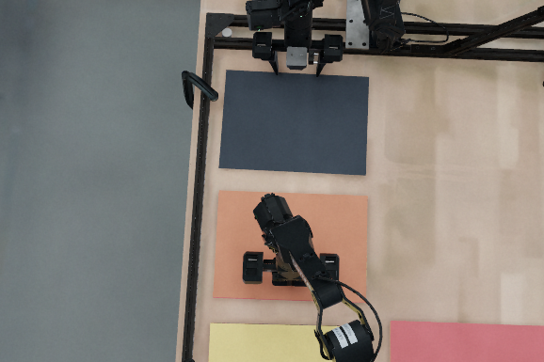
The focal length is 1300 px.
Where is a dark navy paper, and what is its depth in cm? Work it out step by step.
Position in the image: (254, 129)
Edges: (222, 119), (366, 126)
Size in pixels = √((366 - 222)² + (126 - 119)²) = 144 px
Actual size ≈ 30.3 cm
Depth = focal length · actual size / size in pixels = 1300 · 30.3 / 144 = 273.5 cm
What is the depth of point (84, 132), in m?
3.587
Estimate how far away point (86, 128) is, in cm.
359.1
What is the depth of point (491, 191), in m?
2.684
